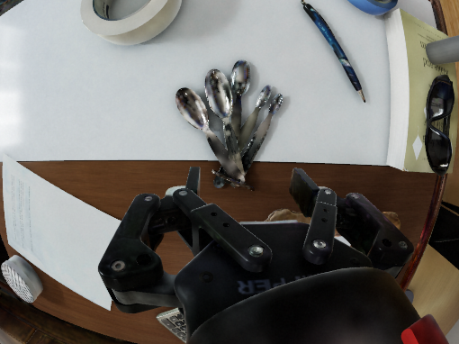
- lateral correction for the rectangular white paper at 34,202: left
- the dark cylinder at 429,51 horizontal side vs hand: right
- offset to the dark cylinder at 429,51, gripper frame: 0.249 m right; 0.151 m up; 0.035 m forward
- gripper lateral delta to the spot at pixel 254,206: 0.024 m right
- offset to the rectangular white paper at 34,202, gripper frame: 0.321 m left; 0.086 m down; 0.083 m forward
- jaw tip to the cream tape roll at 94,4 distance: 0.248 m
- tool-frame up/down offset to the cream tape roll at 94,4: 0.174 m up
